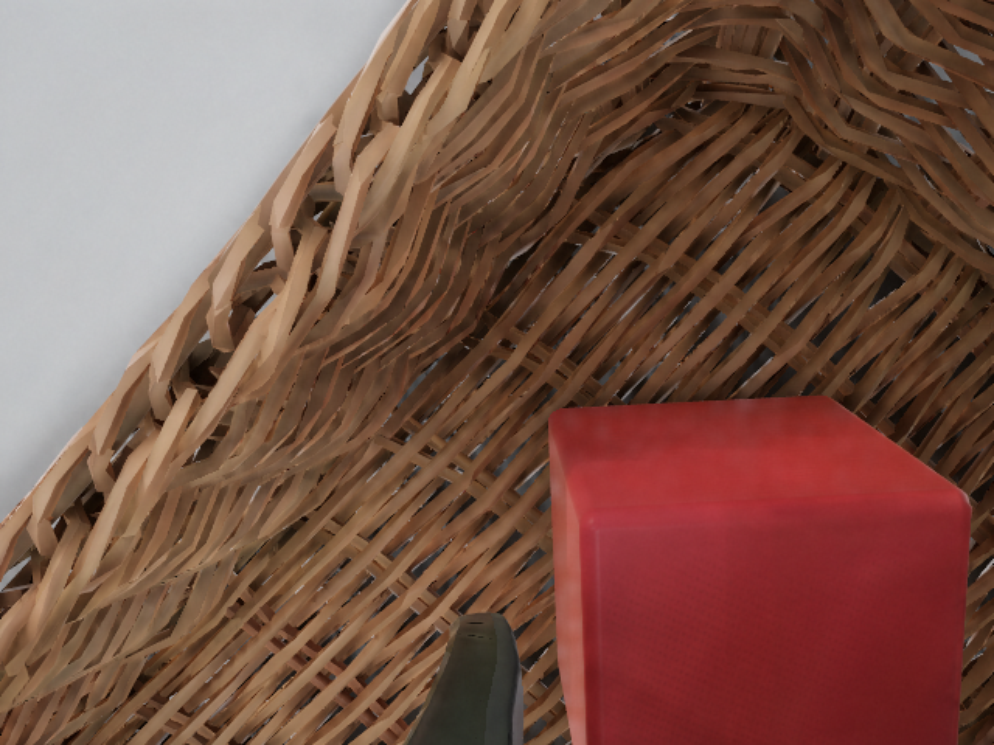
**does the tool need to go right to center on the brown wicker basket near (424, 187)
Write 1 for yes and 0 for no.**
0

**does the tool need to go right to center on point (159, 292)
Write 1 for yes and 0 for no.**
0

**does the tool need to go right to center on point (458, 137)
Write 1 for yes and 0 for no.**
0

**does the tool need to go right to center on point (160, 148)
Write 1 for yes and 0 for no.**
0

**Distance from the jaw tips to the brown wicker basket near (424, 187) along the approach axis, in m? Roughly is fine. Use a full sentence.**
In the pointing direction, the distance still to close between the jaws and the brown wicker basket near (424, 187) is 0.03 metres.

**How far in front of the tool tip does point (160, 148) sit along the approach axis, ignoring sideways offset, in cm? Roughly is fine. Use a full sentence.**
Moving straight along its axis, the tool tip reaches the level of point (160, 148) after 8 centimetres.

